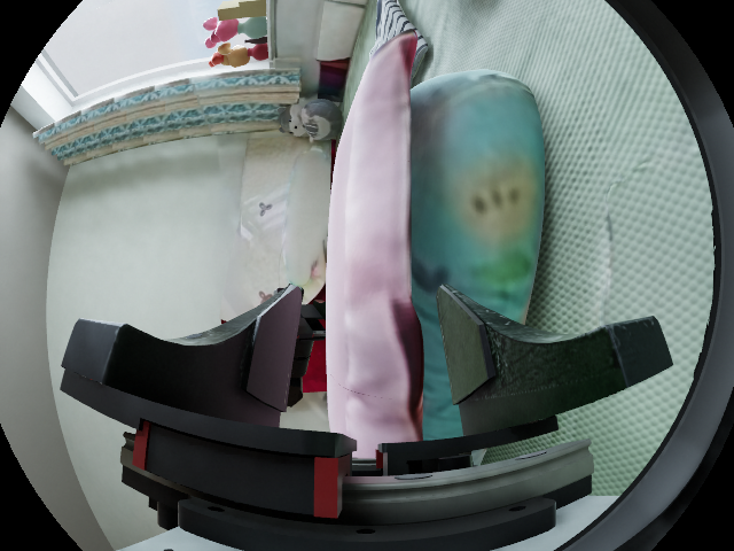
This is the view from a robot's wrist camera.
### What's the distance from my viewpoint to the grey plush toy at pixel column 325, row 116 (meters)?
Approx. 1.164 m

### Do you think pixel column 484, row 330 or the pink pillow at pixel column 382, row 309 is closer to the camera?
Pixel column 484, row 330

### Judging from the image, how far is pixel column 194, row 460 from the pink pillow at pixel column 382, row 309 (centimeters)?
Approx. 13.6 cm

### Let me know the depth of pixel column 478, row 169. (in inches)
Approx. 6.8 in

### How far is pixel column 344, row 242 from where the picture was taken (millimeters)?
Approx. 191 mm

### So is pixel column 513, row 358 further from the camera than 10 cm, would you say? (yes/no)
No

